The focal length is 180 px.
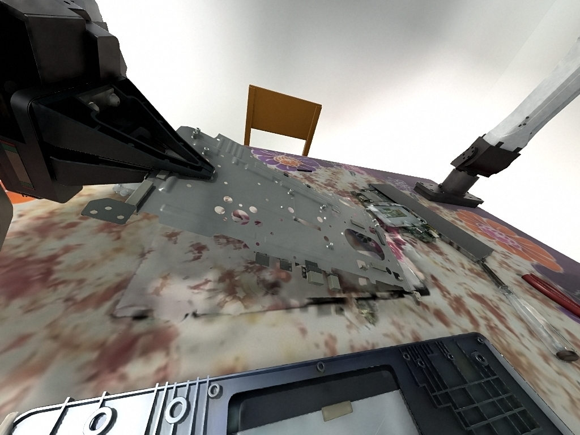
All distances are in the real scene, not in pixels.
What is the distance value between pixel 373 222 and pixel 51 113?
0.31 metres

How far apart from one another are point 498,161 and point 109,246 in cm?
72.0

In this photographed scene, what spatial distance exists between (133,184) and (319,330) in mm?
256

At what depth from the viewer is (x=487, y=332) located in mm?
193

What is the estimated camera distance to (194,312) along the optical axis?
141 millimetres

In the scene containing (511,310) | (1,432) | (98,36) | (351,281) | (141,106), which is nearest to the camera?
(1,432)

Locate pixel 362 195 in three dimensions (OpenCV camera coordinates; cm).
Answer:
(15.9, -4.9, 39.6)

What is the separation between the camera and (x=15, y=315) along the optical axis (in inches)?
4.57

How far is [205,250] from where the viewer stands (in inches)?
7.53

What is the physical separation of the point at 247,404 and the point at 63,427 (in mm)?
78

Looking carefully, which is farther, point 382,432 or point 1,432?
point 382,432

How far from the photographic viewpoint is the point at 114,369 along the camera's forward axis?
0.353 feet

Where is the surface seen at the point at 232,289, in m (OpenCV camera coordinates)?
(-0.052, 0.065, 0.164)

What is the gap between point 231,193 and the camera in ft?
0.48

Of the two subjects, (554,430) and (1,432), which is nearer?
(1,432)

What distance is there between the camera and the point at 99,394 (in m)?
0.10

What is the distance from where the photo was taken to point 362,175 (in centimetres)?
53.8
